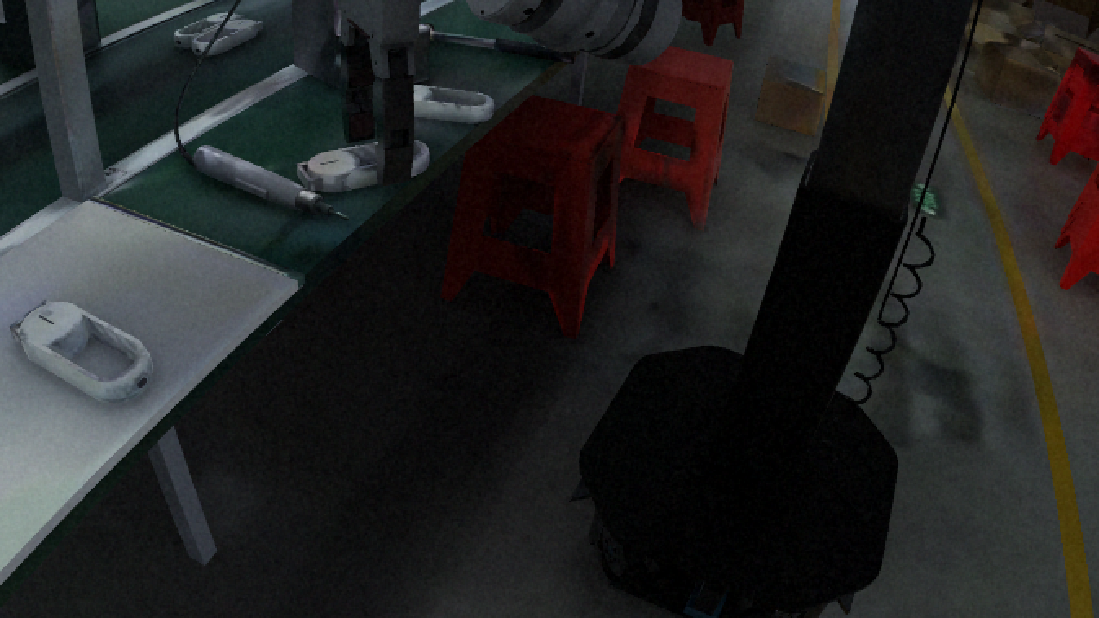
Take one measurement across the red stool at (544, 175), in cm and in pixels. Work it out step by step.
Physical size ≈ 45.8 cm
Opposite edges: (525, 285), (558, 101)
Size in the image = sqrt((558 - 525)^2 + (285 - 101)^2) = 187 px
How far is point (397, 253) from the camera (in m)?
2.064
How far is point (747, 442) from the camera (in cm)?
111.4
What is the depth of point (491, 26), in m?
1.371
